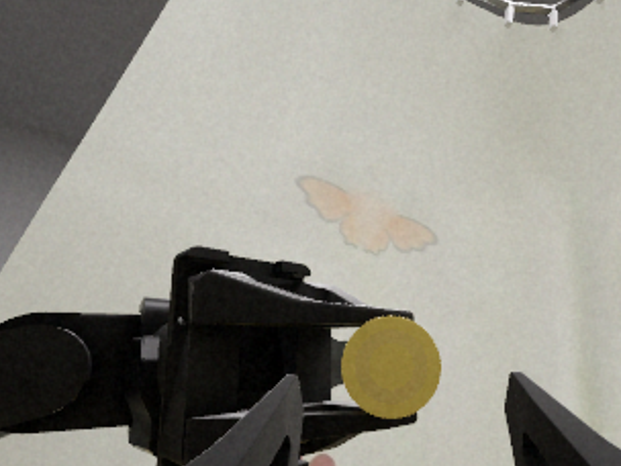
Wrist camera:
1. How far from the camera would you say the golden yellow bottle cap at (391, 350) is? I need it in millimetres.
114
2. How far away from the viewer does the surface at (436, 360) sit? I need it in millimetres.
110
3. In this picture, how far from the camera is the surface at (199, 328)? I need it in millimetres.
162
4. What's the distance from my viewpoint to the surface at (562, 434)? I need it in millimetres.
65
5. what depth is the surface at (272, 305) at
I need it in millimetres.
141
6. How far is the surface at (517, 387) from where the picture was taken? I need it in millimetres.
88
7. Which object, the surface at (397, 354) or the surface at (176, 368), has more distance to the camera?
surface at (176, 368)
